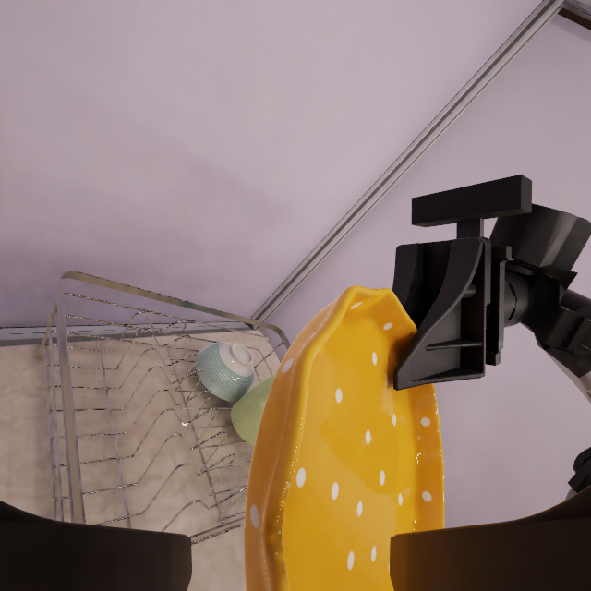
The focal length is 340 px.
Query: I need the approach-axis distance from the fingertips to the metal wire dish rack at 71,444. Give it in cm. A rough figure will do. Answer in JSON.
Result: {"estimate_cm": 17}
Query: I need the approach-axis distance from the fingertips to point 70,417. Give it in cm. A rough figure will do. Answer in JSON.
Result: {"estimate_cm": 18}
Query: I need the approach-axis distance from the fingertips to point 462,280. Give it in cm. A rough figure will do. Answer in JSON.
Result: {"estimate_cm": 15}
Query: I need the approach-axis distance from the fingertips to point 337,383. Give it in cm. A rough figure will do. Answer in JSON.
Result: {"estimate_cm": 7}
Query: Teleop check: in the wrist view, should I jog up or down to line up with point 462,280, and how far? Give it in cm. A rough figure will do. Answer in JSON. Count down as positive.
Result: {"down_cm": -7}
